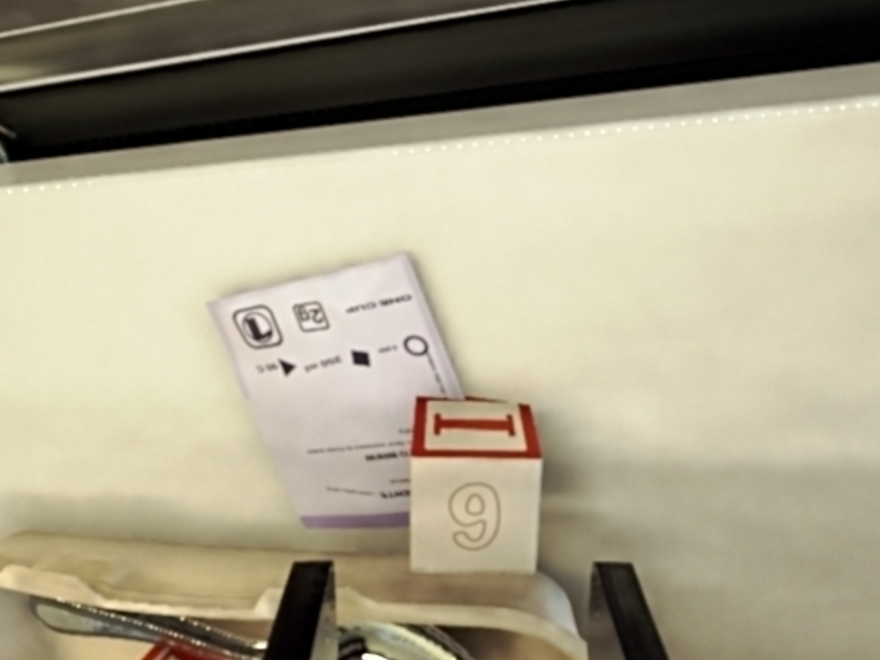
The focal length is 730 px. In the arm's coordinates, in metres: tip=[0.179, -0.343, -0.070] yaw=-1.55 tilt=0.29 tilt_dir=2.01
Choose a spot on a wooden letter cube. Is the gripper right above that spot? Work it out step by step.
Wooden letter cube: pixel (468, 437)
Spot straight below the gripper: (491, 492)
Error right in the picture ≈ -0.008 m
Error up in the picture ≈ 0.007 m
Picture right, in the arm's axes = (cos(yaw), sin(yaw)) = (cos(-1.55), sin(-1.55)) = (0.021, -1.000)
Picture up, in the arm's axes = (-sin(yaw), cos(yaw)) = (1.000, 0.021)
Move = error right × picture right + error up × picture up = -0.008 × (0.021, -1.000) + 0.007 × (1.000, 0.021) = (0.007, 0.008) m
New position = tip + move = (0.179, -0.343) + (0.007, 0.008) = (0.186, -0.335) m
Length of the move = √(0.007² + 0.008²) = 0.011 m
Lined up (within 0.02 m)? 0.011 < 0.02, so yes
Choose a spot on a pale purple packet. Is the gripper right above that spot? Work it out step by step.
Pale purple packet: pixel (346, 332)
Spot straight below the gripper: (491, 492)
Error right in the picture ≈ -0.043 m
Error up in the picture ≈ 0.023 m
Picture right, in the arm's axes = (cos(yaw), sin(yaw)) = (cos(-1.55), sin(-1.55)) = (0.021, -1.000)
Picture up, in the arm's axes = (-sin(yaw), cos(yaw)) = (1.000, 0.021)
Move = error right × picture right + error up × picture up = -0.043 × (0.021, -1.000) + 0.023 × (1.000, 0.021) = (0.022, 0.043) m
New position = tip + move = (0.179, -0.343) + (0.022, 0.043) = (0.201, -0.300) m
Length of the move = √(0.022² + 0.043²) = 0.048 m
Lined up (within 0.02 m)? 0.048 ≥ 0.02, so no
